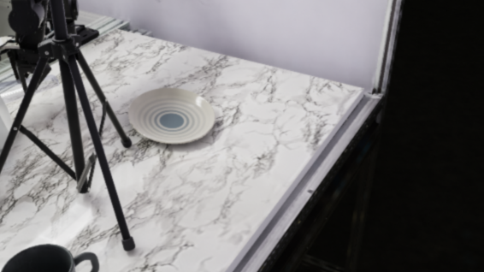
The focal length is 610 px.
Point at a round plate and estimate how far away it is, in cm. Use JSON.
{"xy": [179, 116], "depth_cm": 128.0}
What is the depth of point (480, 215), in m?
2.19
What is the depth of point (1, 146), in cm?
118.4
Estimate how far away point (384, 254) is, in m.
2.02
